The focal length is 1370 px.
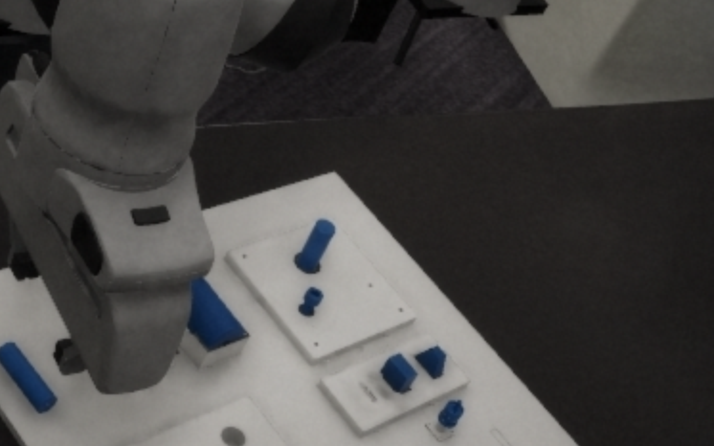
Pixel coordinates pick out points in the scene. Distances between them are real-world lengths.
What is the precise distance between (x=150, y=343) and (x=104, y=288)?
0.05 m

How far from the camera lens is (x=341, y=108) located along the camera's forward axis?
2531mm

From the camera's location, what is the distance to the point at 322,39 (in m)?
0.76

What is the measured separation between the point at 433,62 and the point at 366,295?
5.804ft

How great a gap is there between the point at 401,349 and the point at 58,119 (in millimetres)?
400

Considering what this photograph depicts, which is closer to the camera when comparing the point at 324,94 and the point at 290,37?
the point at 290,37

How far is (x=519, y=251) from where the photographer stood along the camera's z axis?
1.18 meters

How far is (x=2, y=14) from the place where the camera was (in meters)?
1.11

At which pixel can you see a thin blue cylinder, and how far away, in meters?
(35, 387), 0.851 meters

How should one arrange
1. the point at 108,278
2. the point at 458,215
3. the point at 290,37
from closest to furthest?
1. the point at 108,278
2. the point at 290,37
3. the point at 458,215

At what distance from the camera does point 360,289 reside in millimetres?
1043

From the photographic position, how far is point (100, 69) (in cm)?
65.7

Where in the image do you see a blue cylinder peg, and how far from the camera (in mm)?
(311,261), 1028 mm

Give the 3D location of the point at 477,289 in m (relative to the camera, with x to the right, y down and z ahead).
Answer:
(0.099, 0.055, 1.125)

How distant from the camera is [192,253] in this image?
0.71m

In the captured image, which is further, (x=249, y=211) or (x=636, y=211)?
(x=636, y=211)

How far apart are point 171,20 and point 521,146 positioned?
2.304 feet

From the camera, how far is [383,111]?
2575mm

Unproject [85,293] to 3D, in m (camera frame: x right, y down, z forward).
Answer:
(-0.149, 0.039, 0.744)
